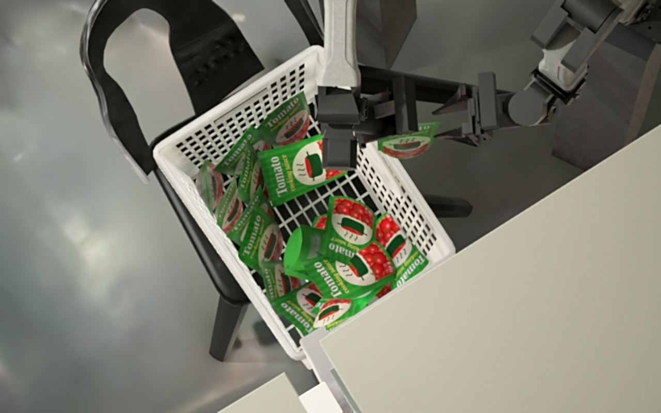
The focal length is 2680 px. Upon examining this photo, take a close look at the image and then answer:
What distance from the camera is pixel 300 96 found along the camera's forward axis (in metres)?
4.98

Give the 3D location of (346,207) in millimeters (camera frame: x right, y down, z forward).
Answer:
(31, 1, 5023)

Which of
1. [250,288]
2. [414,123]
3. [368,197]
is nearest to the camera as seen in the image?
[414,123]

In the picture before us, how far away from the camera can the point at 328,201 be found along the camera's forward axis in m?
5.08

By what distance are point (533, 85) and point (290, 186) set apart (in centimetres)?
83.2

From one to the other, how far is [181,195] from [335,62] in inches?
27.04

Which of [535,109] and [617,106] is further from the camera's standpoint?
[617,106]

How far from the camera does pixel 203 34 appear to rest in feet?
16.40

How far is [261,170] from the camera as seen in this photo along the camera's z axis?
16.431 feet

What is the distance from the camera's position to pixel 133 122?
499.5 cm

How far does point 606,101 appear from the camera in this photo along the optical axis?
16.064 feet

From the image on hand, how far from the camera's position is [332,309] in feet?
16.04

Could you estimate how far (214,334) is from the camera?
5.34m

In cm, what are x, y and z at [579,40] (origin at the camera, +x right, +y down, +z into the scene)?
(38.5, -25.7, 414.4)

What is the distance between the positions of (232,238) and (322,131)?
0.67m

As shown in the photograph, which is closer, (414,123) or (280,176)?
(414,123)

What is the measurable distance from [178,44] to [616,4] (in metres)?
1.11
